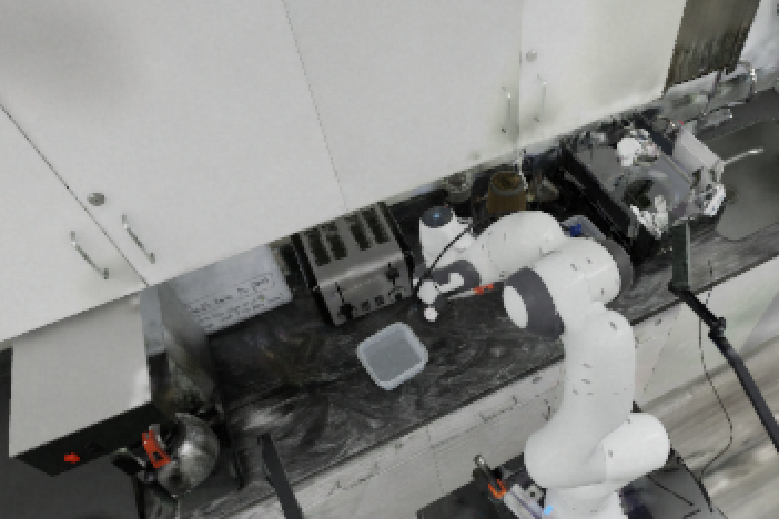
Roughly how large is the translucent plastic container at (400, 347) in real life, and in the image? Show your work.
Actual size ≈ 14.8 cm
Edge pixels: (368, 371), (416, 339)
Size in the image = √((416 - 368)² + (371 - 339)²) = 58 px
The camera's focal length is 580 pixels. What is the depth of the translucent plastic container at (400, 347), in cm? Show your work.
Depth = focal length · actual size / size in the image = 580 · 14.8 / 58 = 148.0 cm
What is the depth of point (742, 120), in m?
2.02
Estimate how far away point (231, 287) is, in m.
1.53
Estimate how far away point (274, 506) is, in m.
1.38
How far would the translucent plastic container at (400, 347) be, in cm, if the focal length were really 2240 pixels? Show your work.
Depth = focal length · actual size / size in the image = 2240 · 14.8 / 58 = 571.6 cm
